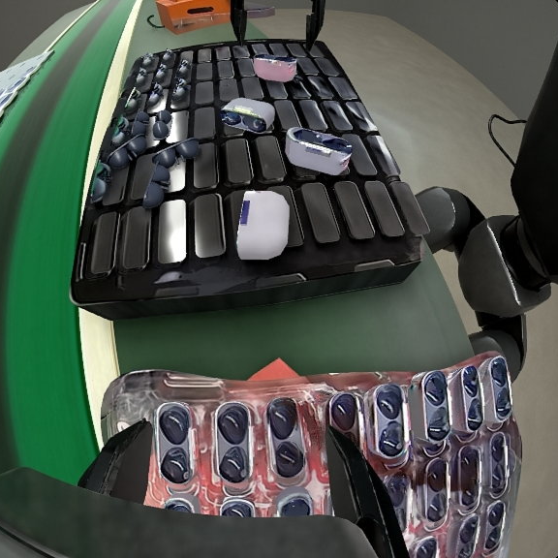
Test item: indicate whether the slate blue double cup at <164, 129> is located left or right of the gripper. left
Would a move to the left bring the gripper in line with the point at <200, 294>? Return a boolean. True
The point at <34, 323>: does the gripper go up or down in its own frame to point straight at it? Down
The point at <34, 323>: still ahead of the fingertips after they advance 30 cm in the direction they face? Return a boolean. False
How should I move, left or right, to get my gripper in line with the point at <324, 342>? right
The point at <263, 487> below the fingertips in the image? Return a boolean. True
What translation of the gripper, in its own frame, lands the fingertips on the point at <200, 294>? 3.2 cm left, then 2.4 cm up, then 10.3 cm forward
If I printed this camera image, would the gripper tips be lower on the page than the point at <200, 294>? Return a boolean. True
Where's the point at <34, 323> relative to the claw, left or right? left
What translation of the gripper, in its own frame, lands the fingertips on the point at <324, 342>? 7.0 cm right, then 3.3 cm down, then 12.8 cm forward
